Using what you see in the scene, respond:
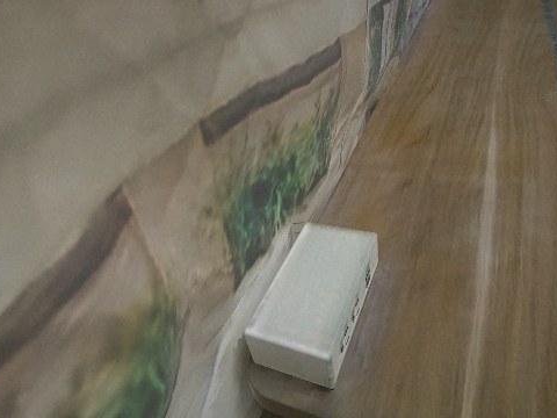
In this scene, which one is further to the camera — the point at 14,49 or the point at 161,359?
the point at 161,359

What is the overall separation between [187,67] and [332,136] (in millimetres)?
254

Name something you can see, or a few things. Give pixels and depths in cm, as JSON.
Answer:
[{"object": "small white box", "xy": [327, 260], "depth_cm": 37.0}]

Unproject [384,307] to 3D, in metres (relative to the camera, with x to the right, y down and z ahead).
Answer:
(0.096, 0.089, 0.380)

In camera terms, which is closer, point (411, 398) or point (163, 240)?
point (163, 240)

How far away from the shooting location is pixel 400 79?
75.8 centimetres

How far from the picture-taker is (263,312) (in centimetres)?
33.6

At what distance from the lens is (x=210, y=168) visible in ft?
0.819

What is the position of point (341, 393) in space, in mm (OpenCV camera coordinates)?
(49, 142, 324)

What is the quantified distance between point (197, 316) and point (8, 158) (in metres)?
0.163

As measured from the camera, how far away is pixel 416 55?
2.747 ft

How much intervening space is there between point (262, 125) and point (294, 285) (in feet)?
0.453

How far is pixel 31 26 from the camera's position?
13.2 cm

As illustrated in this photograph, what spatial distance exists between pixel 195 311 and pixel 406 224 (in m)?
0.283

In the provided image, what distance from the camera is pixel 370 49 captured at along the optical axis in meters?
0.530

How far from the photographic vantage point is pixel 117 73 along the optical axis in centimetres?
16.9

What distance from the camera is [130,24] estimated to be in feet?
0.553

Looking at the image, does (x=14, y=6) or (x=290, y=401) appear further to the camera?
(x=290, y=401)
